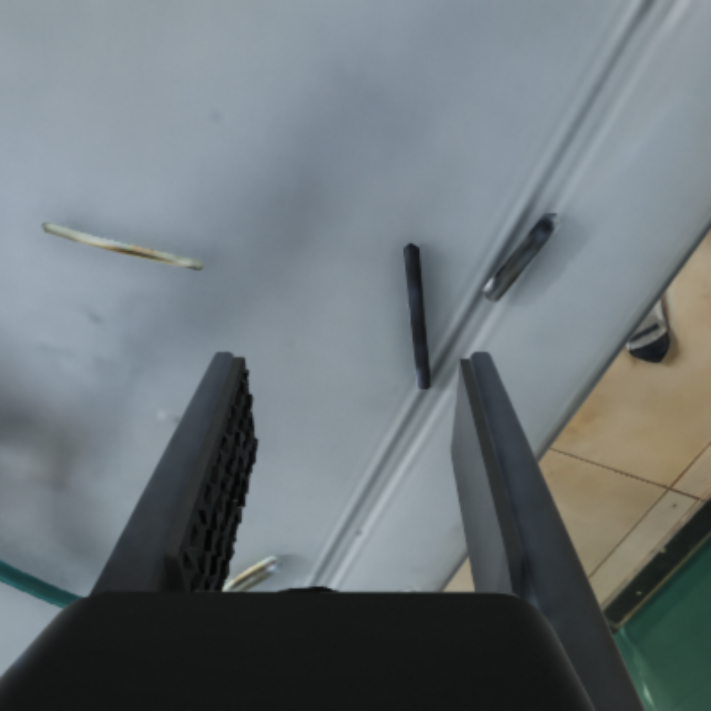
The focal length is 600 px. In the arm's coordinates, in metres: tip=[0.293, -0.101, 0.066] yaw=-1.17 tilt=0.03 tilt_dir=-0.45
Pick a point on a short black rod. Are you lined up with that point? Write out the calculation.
Short black rod: at (418, 308)
Where the gripper would land: (352, 297)
Error right in the image ≈ 0.019 m
Error up in the image ≈ -0.002 m
Image right, in the arm's axes = (cos(yaw), sin(yaw)) = (cos(-1.17), sin(-1.17)) = (0.390, -0.921)
Image up, in the arm's axes = (-sin(yaw), cos(yaw)) = (0.921, 0.390)
Move = error right * image right + error up * image up = 0.019 * (0.390, -0.921) + (-0.002) * (0.921, 0.390) = (0.006, -0.018) m
Target = tip + move = (0.293, -0.101) + (0.006, -0.018) = (0.299, -0.119) m
Distance to move = sqrt(0.006^2 + (-0.018)^2) = 0.019 m
Lined up (within 0.02 m)? 0.019 < 0.02, so yes
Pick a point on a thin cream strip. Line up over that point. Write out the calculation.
Thin cream strip: at (95, 242)
Where the gripper would land: (352, 297)
Error right in the image ≈ -0.068 m
Error up in the image ≈ 0.018 m
Image right, in the arm's axes = (cos(yaw), sin(yaw)) = (cos(-1.17), sin(-1.17)) = (0.390, -0.921)
Image up, in the arm's axes = (-sin(yaw), cos(yaw)) = (0.921, 0.390)
Move = error right * image right + error up * image up = -0.068 * (0.390, -0.921) + 0.018 * (0.921, 0.390) = (-0.010, 0.070) m
Target = tip + move = (0.293, -0.101) + (-0.010, 0.070) = (0.283, -0.031) m
Distance to move = sqrt((-0.010)^2 + 0.070^2) = 0.071 m
Lined up to begin with (within 0.02 m)? 0.071 >= 0.02, so no
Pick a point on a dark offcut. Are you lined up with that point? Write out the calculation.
Dark offcut: at (530, 244)
Where the gripper would land: (352, 297)
Error right in the image ≈ 0.048 m
Error up in the image ≈ 0.016 m
Image right, in the arm's axes = (cos(yaw), sin(yaw)) = (cos(-1.17), sin(-1.17)) = (0.390, -0.921)
Image up, in the arm's axes = (-sin(yaw), cos(yaw)) = (0.921, 0.390)
Move = error right * image right + error up * image up = 0.048 * (0.390, -0.921) + 0.016 * (0.921, 0.390) = (0.033, -0.038) m
Target = tip + move = (0.293, -0.101) + (0.033, -0.038) = (0.326, -0.139) m
Distance to move = sqrt(0.033^2 + (-0.038)^2) = 0.050 m
Lined up (within 0.02 m)? 0.050 >= 0.02, so no
